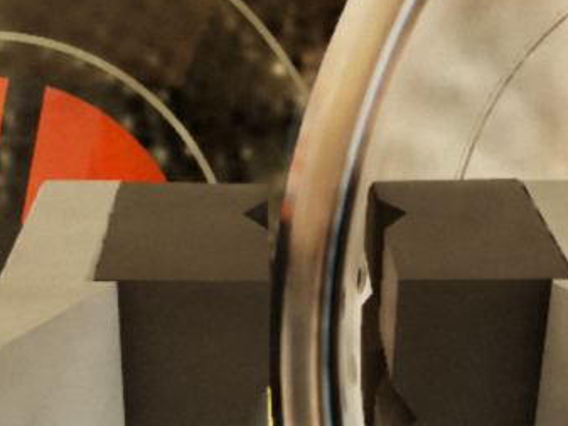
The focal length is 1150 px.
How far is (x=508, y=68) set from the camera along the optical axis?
100 mm

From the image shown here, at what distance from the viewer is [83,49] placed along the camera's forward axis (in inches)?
5.45

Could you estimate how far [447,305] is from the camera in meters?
0.062

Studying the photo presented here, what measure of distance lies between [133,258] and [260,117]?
8.1 cm

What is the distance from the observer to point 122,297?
0.061m

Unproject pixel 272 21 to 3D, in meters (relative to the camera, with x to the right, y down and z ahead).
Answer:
(-0.001, -0.024, 0.141)

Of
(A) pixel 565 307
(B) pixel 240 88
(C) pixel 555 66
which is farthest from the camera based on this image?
(B) pixel 240 88

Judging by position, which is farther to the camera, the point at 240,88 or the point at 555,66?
the point at 240,88

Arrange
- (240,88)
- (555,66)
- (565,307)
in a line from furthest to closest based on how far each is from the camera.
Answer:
(240,88), (555,66), (565,307)

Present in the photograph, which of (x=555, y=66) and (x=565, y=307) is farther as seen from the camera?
(x=555, y=66)

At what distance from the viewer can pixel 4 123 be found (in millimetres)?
139

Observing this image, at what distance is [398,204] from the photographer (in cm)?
7.0

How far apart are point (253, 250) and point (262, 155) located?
8.0cm

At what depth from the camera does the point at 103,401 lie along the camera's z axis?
6.1 cm

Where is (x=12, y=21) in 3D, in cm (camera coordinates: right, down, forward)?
(-3.3, -2.3, 13.7)

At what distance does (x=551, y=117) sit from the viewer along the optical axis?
4.14 inches

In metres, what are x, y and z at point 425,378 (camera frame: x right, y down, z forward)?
(0.008, 0.009, 0.064)

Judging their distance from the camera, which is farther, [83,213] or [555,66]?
[555,66]

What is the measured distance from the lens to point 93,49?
13.9 cm
